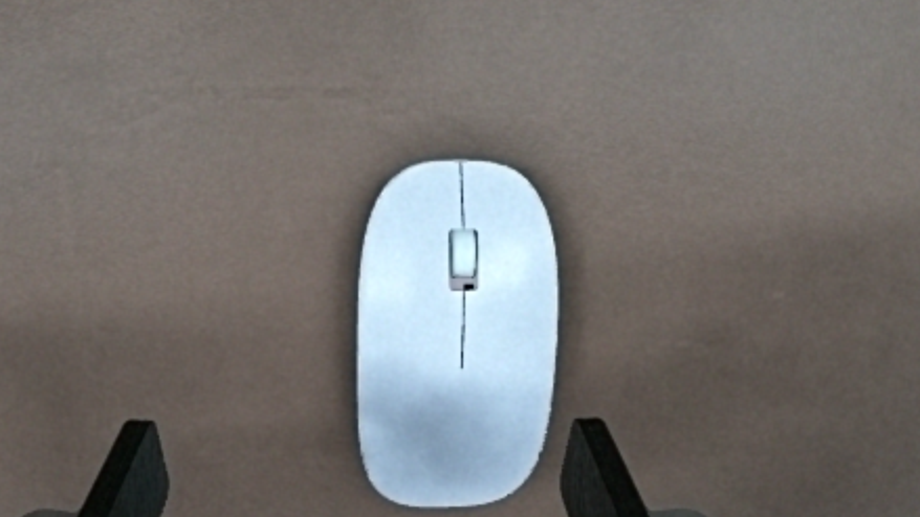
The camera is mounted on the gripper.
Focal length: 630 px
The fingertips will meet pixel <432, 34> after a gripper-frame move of 2.1 centimeters to the right, 7.9 centimeters up and 8.6 centimeters forward.
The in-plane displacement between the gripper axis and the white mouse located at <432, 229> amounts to 1.9 centimeters to the right and 2.6 centimeters up.
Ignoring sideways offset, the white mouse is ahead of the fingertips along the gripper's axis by 5.3 centimeters.
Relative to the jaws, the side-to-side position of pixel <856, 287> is 19.7 centimeters to the right.
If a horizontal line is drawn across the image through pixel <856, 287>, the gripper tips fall below it.
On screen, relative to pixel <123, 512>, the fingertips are higher.
